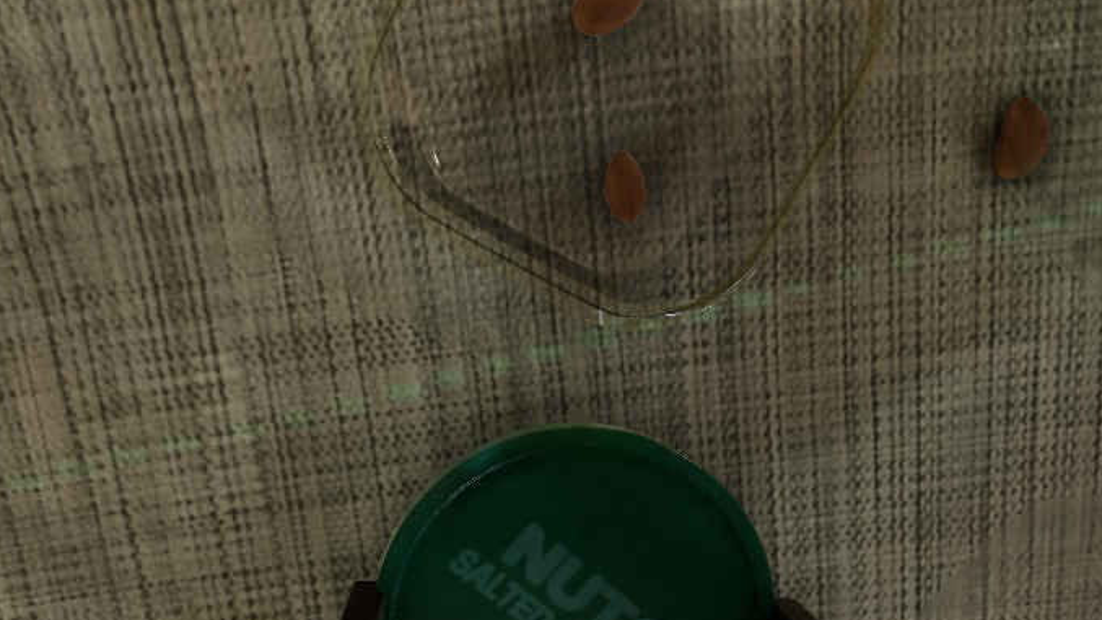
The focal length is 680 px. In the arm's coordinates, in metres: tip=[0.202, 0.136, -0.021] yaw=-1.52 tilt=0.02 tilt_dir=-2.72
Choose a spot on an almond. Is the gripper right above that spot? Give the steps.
Almond: at (604, 7)
Where the gripper would land: (548, 569)
Gap right in the picture ≈ 0.000 m
Gap up in the picture ≈ 0.136 m
Picture right, in the arm's axes = (cos(yaw), sin(yaw)) = (cos(-1.52), sin(-1.52)) = (0.051, -0.999)
Picture up, in the arm's axes = (-sin(yaw), cos(yaw)) = (0.999, 0.051)
Move = gap right * picture right + gap up * picture up = 0.000 * (0.051, -0.999) + 0.136 * (0.999, 0.051) = (0.136, 0.007) m
Goal = tip + move = (0.202, 0.136) + (0.136, 0.007) = (0.338, 0.143) m
Length of the move = sqrt(0.136^2 + 0.007^2) = 0.136 m
Lined up (within 0.02 m)? 0.136 >= 0.02, so no
